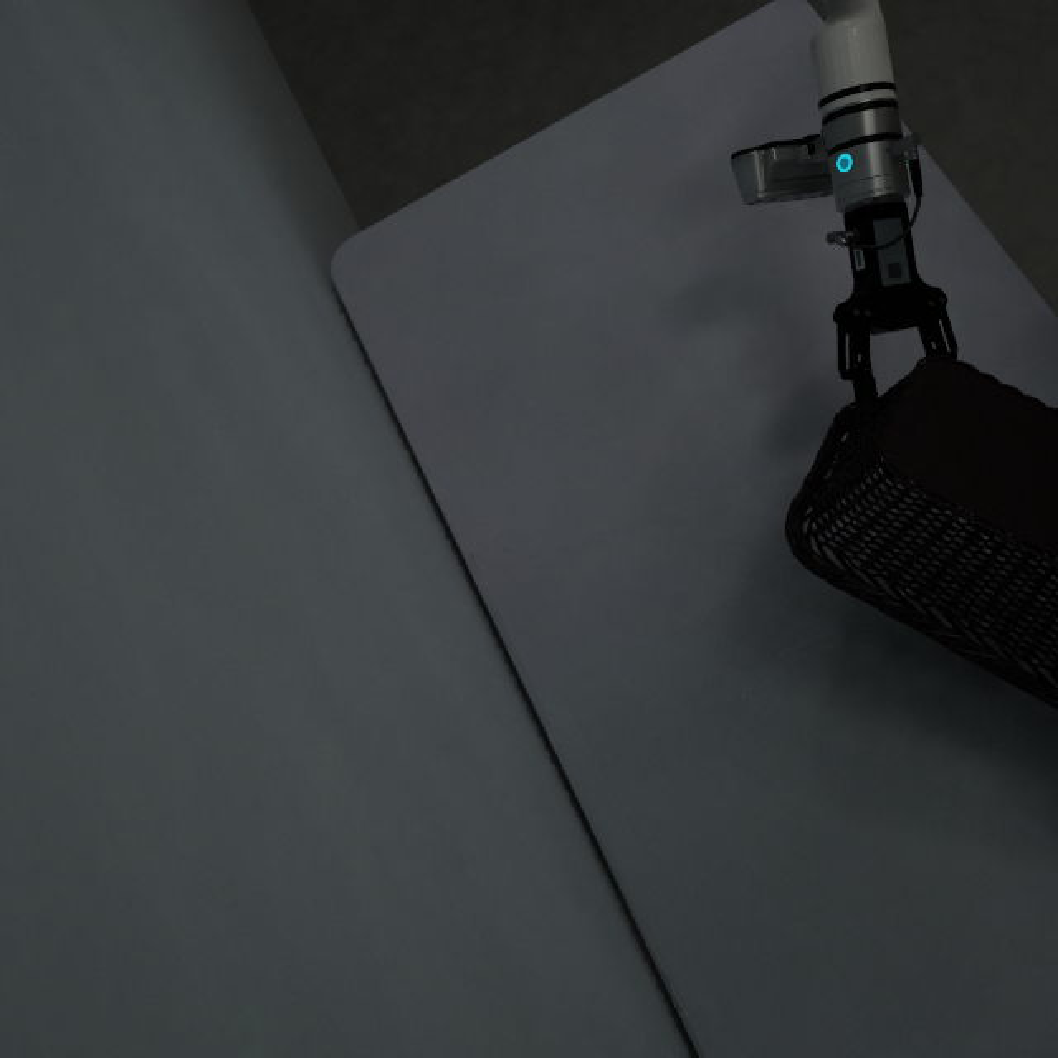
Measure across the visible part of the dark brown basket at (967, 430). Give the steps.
Actual size ≈ 19.5 cm
Edges: (910, 626), (1036, 398)
Size in pixels = √((1036 - 910)² + (626 - 398)²) = 260 px
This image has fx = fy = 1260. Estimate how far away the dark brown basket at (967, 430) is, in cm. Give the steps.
Depth = focal length × actual size / size in pixels = 1260 × 19.5 / 260 = 94.5 cm
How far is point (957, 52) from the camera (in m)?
2.157
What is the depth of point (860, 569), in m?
0.930
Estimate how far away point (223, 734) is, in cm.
42.6
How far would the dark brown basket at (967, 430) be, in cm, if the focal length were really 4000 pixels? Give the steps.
Depth = focal length × actual size / size in pixels = 4000 × 19.5 / 260 = 300.0 cm
